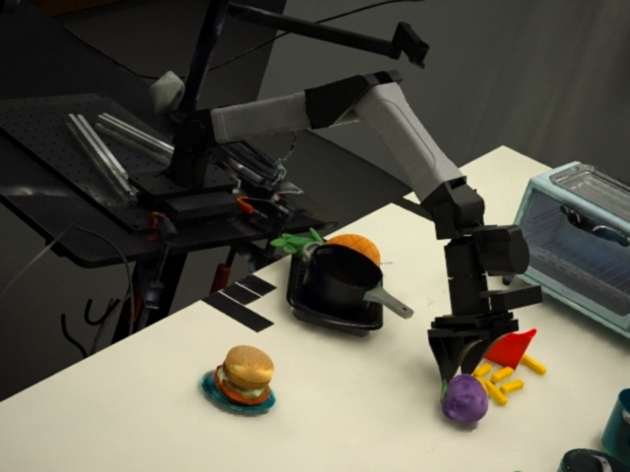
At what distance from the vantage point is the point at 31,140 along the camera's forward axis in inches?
102.84

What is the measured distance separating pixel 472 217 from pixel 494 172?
95.8 cm

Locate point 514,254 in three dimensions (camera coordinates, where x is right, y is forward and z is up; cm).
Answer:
(28.3, 220.8, -2.6)

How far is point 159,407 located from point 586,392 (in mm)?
742

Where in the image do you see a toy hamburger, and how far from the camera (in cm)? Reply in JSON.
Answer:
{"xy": [256, 367], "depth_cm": 206.6}

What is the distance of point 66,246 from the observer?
2.339 meters

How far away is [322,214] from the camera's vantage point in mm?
2746

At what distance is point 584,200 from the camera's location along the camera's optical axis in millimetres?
2600

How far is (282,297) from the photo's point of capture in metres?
2.417

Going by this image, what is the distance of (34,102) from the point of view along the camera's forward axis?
2.755 metres

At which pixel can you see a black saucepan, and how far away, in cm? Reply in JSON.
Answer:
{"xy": [339, 288], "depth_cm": 233.2}

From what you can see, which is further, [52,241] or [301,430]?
[52,241]

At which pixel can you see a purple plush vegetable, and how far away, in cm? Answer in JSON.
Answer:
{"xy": [463, 401], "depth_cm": 219.1}

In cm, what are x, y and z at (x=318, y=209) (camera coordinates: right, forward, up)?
(0.6, 276.0, 4.6)

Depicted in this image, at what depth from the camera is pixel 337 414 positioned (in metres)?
2.151

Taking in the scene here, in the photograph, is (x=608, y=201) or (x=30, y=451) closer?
(x=30, y=451)

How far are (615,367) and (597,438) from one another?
10.21 inches

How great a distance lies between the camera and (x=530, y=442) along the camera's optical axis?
2.238 m

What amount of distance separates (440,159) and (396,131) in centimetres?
7.8

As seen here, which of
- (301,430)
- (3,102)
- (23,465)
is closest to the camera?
(23,465)
